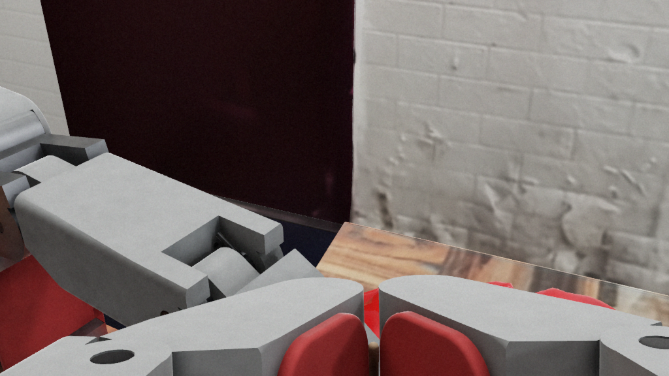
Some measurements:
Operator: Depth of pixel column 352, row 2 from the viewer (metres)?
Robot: 1.57 metres.
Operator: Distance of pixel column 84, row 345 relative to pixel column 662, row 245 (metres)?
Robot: 1.63 metres.
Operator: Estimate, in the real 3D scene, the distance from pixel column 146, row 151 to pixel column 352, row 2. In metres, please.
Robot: 0.80 metres.
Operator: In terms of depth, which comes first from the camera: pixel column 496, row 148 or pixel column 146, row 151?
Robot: Pixel column 496, row 148.
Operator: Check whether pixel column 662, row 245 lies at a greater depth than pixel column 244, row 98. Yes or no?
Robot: No.
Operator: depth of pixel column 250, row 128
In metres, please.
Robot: 1.85 metres.
